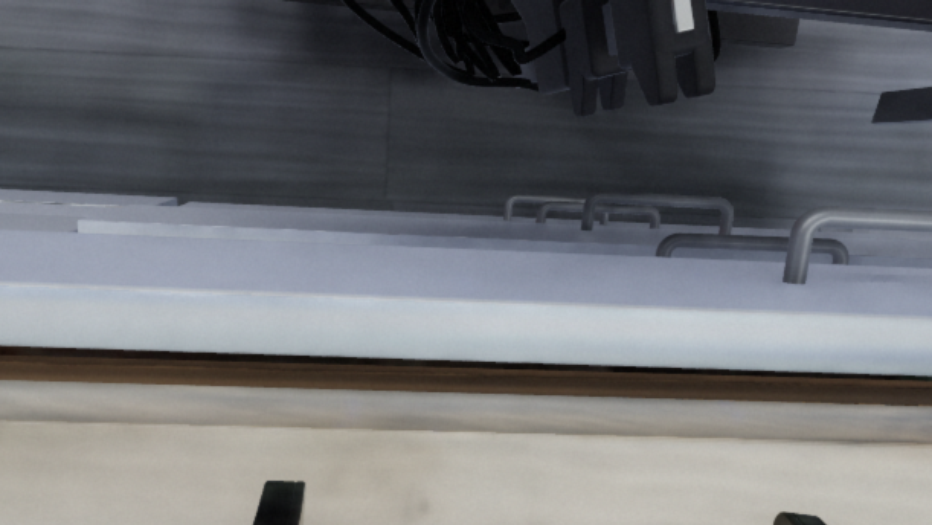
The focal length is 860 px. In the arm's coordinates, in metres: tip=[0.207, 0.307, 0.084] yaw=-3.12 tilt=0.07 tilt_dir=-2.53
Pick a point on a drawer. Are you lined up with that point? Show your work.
Drawer: at (687, 238)
Going straight down, the gripper lands at: (492, 449)
Offset right in the picture ≈ 0.150 m
Offset up in the picture ≈ 0.032 m
Picture right, in the arm's axes = (cos(yaw), sin(yaw)) = (cos(-3.12), sin(-3.12)) = (-1.000, -0.022)
Picture up, in the arm's axes = (-sin(yaw), cos(yaw)) = (0.022, -1.000)
Move = offset right · picture right + offset up · picture up = 0.150 · (-1.000, -0.022) + 0.032 · (0.022, -1.000) = (-0.149, -0.035) m
New position = tip + move = (0.207, 0.307) + (-0.149, -0.035) = (0.058, 0.272) m
Distance to move = √((-0.149)² + (-0.035)²) = 0.153 m
Lined up (within 0.02 m)? 0.153 ≥ 0.02, so no
